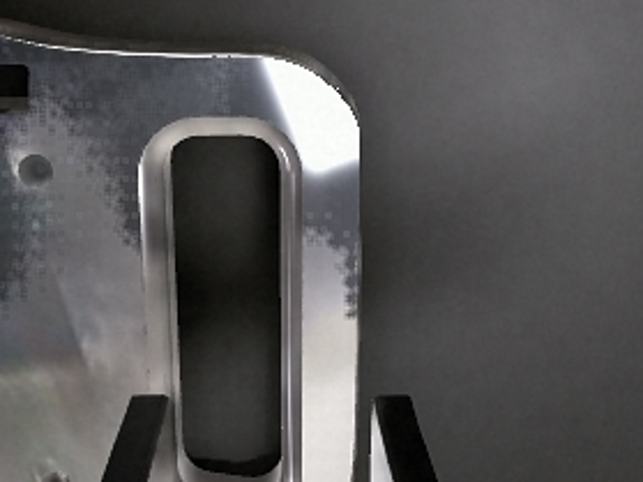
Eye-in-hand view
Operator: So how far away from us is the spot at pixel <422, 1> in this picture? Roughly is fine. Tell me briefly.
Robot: Depth: 7 inches.
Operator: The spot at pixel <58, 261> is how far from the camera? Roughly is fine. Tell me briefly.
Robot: The spot at pixel <58, 261> sits about 7 inches away.
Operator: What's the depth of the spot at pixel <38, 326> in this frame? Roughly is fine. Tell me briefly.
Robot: Roughly 8 inches from the viewpoint.
